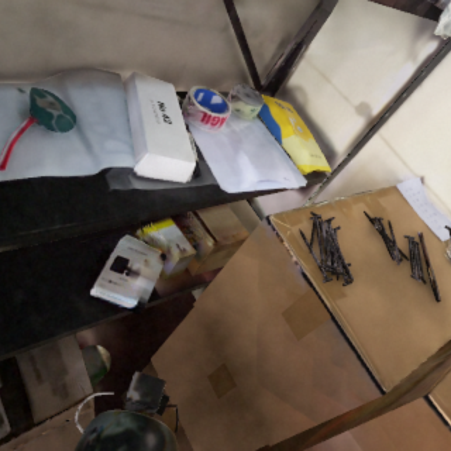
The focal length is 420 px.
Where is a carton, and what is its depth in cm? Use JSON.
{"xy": [295, 381], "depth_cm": 65.3}
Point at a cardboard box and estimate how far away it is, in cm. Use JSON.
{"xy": [206, 400], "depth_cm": 87.2}
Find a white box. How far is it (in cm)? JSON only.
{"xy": [147, 99], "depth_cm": 74.9}
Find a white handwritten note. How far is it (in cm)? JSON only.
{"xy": [429, 213], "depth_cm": 85.4}
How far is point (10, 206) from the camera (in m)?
0.564
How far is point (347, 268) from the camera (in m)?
0.617
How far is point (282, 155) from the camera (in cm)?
93.6
